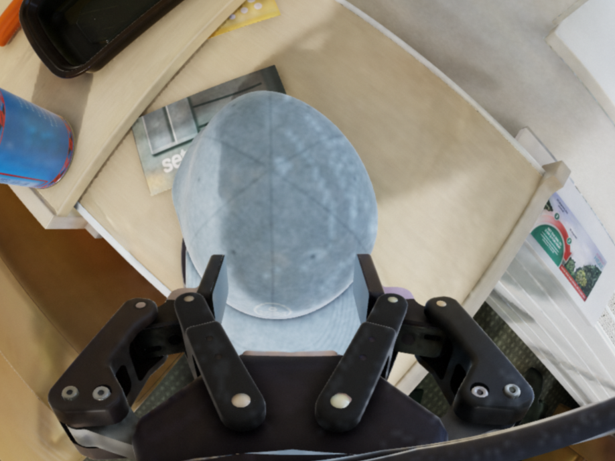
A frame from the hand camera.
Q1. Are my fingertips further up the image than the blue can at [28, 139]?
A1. No.

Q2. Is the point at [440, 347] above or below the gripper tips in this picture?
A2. Below.

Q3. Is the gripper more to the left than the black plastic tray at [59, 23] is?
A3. No.

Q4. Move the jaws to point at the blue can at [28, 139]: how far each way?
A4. 20.3 centimeters to the left, 6.2 centimeters up.

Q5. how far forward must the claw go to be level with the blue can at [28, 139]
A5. About 7.6 centimeters.

